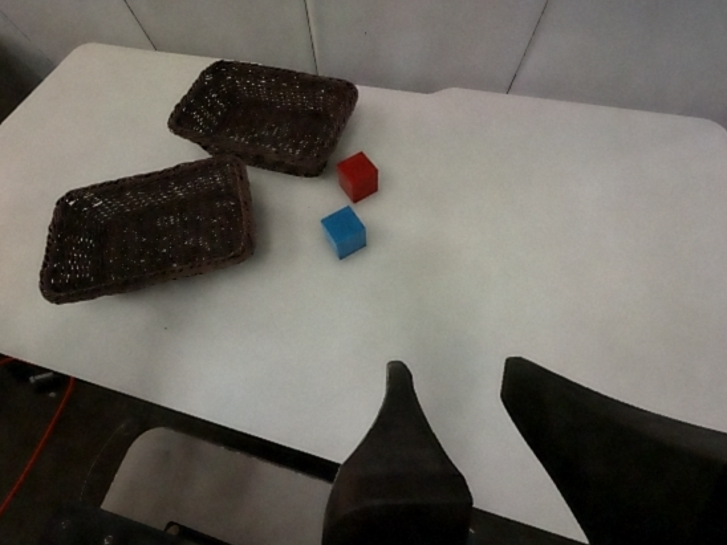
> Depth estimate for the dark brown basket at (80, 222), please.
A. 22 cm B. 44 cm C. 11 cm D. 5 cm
B. 44 cm
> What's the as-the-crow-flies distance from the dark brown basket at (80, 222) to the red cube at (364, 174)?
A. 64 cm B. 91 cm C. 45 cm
C. 45 cm
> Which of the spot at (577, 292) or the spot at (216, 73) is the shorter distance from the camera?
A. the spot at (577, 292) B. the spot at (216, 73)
A. the spot at (577, 292)
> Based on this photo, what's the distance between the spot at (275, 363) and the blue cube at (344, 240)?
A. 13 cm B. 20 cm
B. 20 cm
